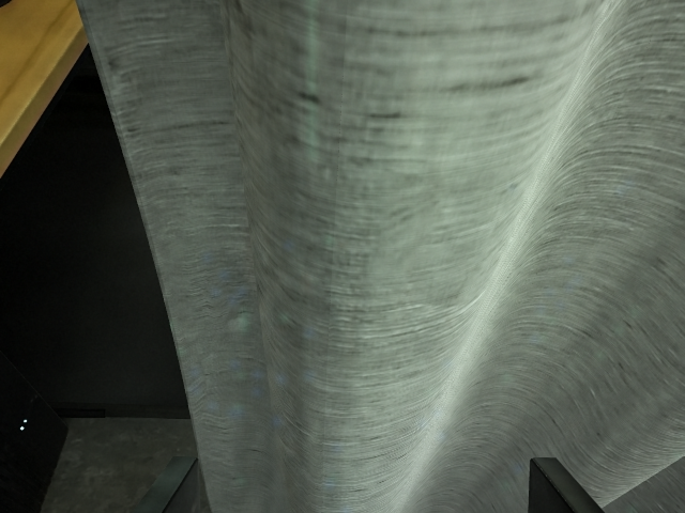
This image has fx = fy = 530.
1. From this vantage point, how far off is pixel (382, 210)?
roughly 11.3 centimeters
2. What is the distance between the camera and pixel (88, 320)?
roughly 165.0 centimeters
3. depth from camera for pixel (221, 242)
roughly 26.6 centimeters
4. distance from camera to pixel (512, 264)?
roughly 24.0 centimeters
